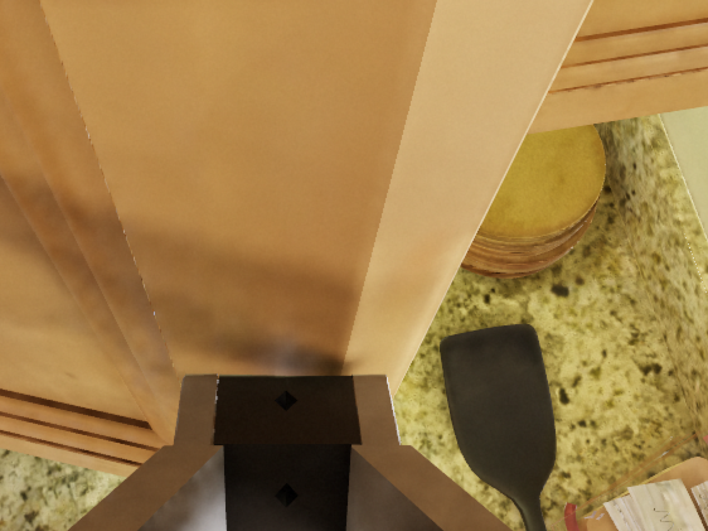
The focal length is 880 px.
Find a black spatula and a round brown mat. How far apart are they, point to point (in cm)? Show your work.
Black spatula: pixel (502, 406), depth ~ 81.2 cm
Round brown mat: pixel (499, 261), depth ~ 82.7 cm
Difference across the image ~ 13.5 cm
Depth difference = 82.7 - 81.2 = 1.5 cm
Straight-line distance = sqrt(difference across the image**2 + depth difference**2) = sqrt(13.5**2 + 1.5**2) = 13.6 cm
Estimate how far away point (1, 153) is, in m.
0.102
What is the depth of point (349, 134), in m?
0.069
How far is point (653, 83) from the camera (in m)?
0.324
